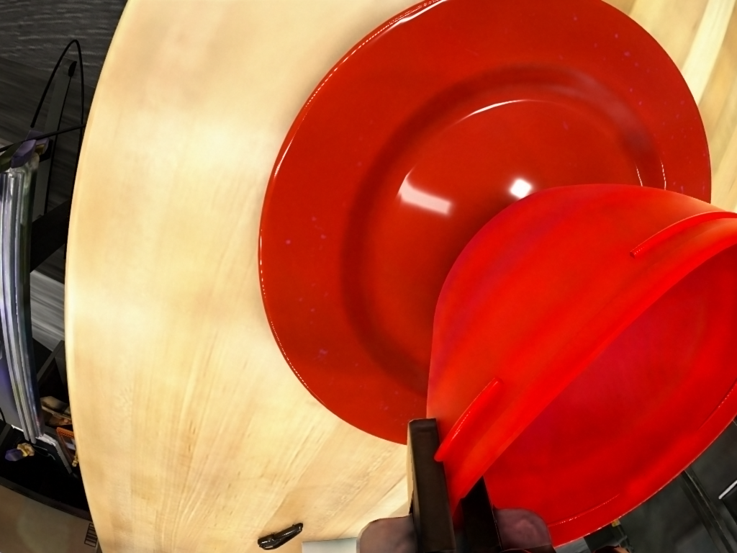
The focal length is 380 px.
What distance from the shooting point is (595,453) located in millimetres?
141

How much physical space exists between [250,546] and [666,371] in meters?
0.406

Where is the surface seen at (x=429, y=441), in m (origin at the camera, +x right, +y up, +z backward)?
(0.014, -0.038, -0.081)

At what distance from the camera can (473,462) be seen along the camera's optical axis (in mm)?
64

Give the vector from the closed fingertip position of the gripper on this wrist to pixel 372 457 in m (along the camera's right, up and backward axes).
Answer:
(-0.015, -0.088, -0.158)

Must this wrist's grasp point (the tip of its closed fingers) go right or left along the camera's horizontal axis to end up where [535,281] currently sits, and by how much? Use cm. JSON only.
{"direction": "right", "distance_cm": 1.7}

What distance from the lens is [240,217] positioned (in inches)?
6.24

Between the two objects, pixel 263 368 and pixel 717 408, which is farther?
pixel 263 368

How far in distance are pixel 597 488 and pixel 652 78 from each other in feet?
0.626

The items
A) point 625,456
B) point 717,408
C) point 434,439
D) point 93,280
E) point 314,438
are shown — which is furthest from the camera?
point 314,438

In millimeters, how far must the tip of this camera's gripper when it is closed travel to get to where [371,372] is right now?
97

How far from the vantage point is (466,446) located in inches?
2.76

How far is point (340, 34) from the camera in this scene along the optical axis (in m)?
0.127

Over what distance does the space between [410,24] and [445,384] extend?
114mm

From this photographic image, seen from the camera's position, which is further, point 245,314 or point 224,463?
point 224,463

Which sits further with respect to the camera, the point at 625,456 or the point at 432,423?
the point at 625,456

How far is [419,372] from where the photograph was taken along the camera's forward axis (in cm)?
20.7

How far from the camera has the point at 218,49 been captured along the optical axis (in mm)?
123

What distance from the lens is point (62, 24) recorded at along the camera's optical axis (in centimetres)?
72.8

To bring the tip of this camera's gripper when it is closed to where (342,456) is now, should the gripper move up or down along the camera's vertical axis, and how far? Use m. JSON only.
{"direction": "down", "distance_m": 0.085}

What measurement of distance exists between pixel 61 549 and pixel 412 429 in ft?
4.225

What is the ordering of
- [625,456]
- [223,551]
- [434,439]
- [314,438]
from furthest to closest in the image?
[223,551] > [314,438] > [625,456] > [434,439]

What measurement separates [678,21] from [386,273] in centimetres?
22.6

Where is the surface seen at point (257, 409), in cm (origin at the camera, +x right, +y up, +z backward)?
(-6.8, -8.1, -21.5)

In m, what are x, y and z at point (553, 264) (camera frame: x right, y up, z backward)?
(0.039, 0.002, -0.072)

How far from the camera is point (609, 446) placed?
0.455 ft

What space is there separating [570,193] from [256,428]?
21.9 cm
